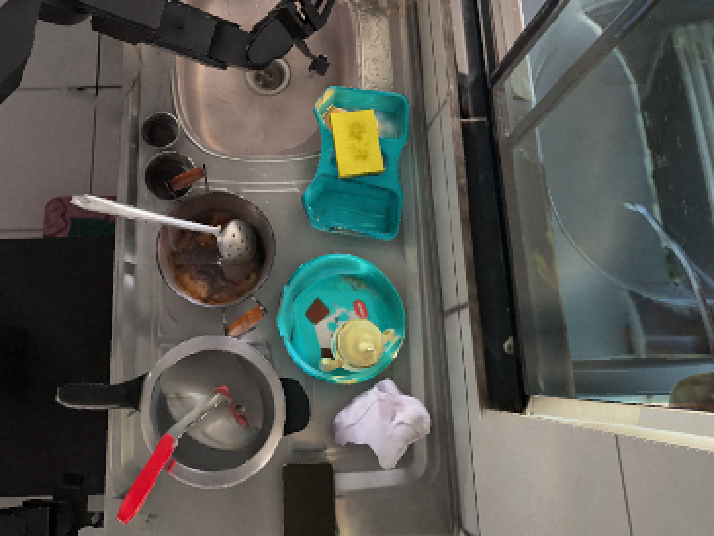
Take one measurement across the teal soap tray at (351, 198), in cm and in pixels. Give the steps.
Actual span ≈ 24.8 cm
Edges: (347, 234), (366, 90)
Apparent span = √((366 − 347)² + (234 − 90)²) = 145 px
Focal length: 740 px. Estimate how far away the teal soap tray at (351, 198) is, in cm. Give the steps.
Distance from the camera = focal length × actual span ÷ apparent span = 740 × 24.8 ÷ 145 = 126.6 cm
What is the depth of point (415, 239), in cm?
120.8
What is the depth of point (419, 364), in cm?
115.0
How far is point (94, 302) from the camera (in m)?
1.835
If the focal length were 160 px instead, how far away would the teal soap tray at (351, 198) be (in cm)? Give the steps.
Distance from the camera = focal length × actual span ÷ apparent span = 160 × 24.8 ÷ 145 = 27.4 cm
